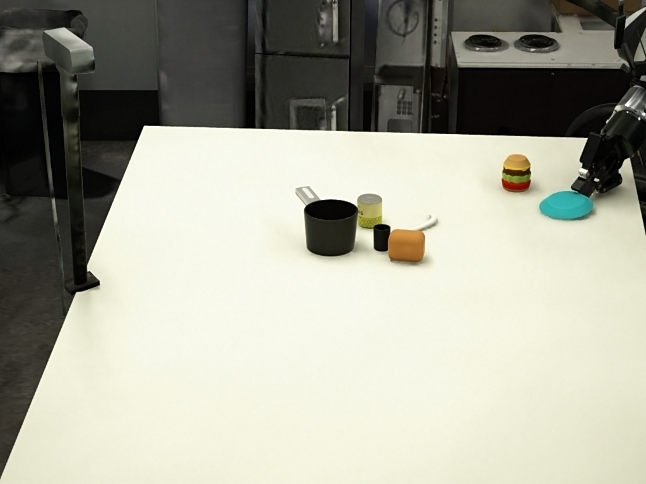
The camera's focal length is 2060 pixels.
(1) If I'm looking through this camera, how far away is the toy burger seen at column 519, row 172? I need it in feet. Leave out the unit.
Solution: 12.3
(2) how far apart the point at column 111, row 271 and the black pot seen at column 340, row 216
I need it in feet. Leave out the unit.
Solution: 1.3
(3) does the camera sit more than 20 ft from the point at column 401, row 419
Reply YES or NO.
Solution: NO.
